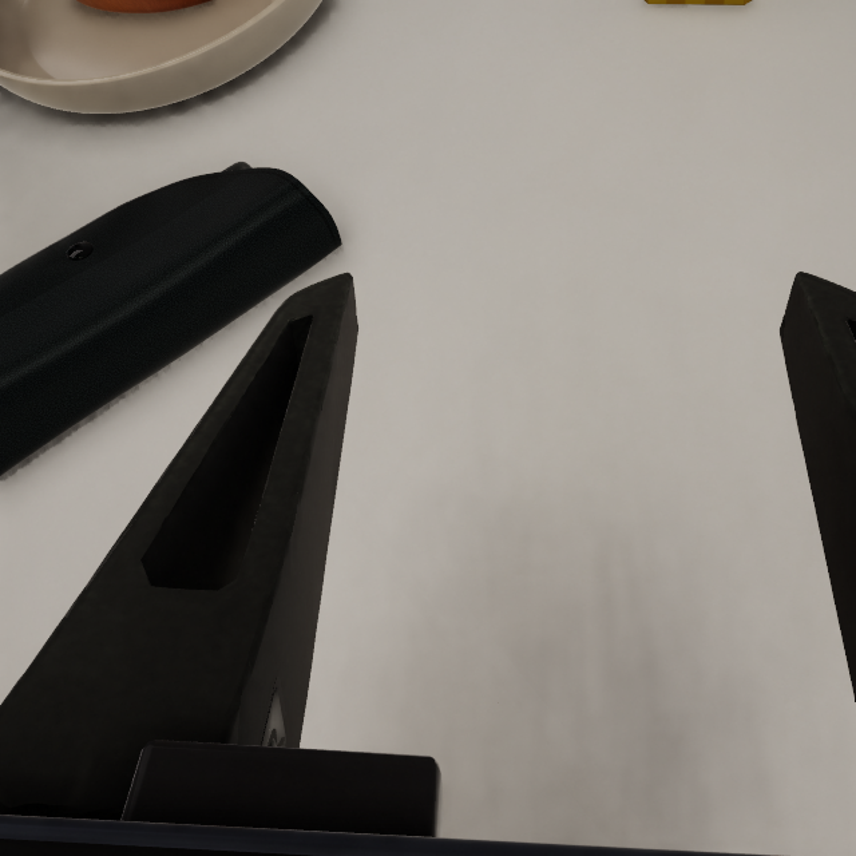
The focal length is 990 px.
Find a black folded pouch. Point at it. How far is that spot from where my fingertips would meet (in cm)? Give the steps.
Where the fingertips would meet: pixel (569, 313), depth: about 12.1 cm
Black folded pouch: pixel (150, 264), depth: about 37.3 cm
Ahead = object depth - fingertip depth = 37.3 - 12.1 = 25.2 cm
Right of the fingertips: about -12.2 cm
Down from the fingertips: about -4.8 cm
Distance = sqrt(ahead^2 + right^2 + down^2) = sqrt(25.2^2 + (-12.2)^2 + (-4.8)^2) = 28.4 cm
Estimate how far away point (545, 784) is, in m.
0.290
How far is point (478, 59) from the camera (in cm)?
45.0
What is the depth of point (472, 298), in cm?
38.3
